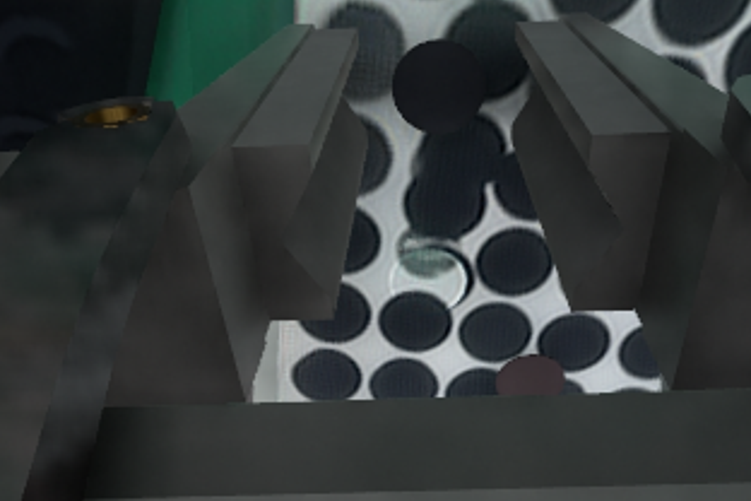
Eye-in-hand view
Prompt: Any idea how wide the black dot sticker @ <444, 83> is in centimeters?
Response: 1.8

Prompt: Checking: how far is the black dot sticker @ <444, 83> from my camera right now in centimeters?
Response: 11.3

